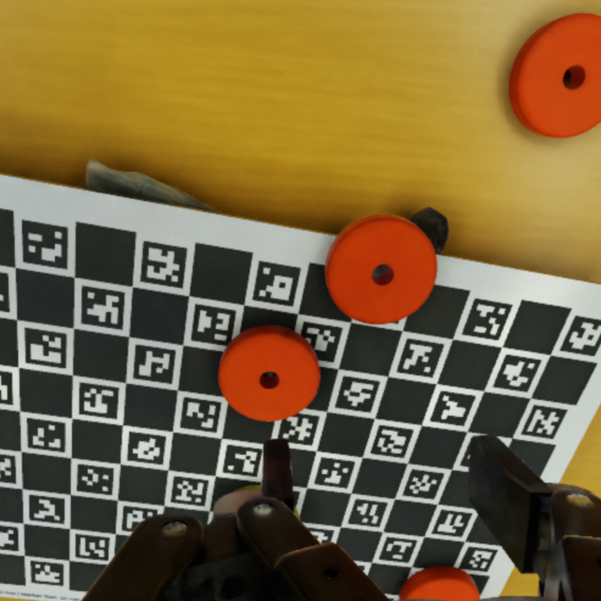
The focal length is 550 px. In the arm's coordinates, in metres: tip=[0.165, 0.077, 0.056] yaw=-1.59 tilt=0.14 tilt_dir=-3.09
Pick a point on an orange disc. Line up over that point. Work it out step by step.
Orange disc: pixel (569, 34)
Going straight down, the gripper lands at: (350, 387)
Offset right in the image ≈ 0.068 m
Offset up in the image ≈ 0.122 m
Image right, in the arm's axes = (cos(yaw), sin(yaw)) = (cos(-1.59), sin(-1.59)) = (-0.019, -1.000)
Image up, in the arm's axes = (-sin(yaw), cos(yaw)) = (1.000, -0.019)
Move = offset right * image right + offset up * image up = 0.068 * (-0.019, -1.000) + 0.122 * (1.000, -0.019) = (0.121, -0.070) m
Target = tip + move = (0.165, 0.077) + (0.121, -0.070) = (0.286, 0.007) m
Distance to move = sqrt(0.121^2 + (-0.070)^2) = 0.140 m
Lined up before the move (within 0.02 m)? 0.140 >= 0.02, so no
